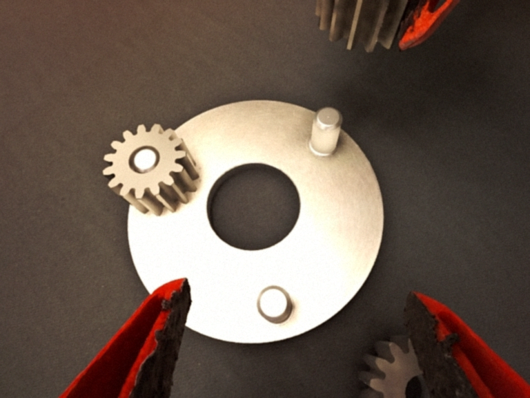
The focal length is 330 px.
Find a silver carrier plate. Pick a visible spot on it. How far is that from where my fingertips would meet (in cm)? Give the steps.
Where the fingertips would meet: pixel (300, 305), depth: about 9.8 cm
Silver carrier plate: pixel (329, 211), depth: about 17.2 cm
Ahead = object depth - fingertip depth = 17.2 - 9.8 = 7.4 cm
Right of the fingertips: about 2.3 cm
Down from the fingertips: about -2.5 cm
Straight-line distance = sqrt(ahead^2 + right^2 + down^2) = sqrt(7.4^2 + 2.3^2 + (-2.5)^2) = 8.1 cm
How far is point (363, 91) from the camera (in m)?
0.21
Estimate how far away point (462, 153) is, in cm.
18.8
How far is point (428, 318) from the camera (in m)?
0.08
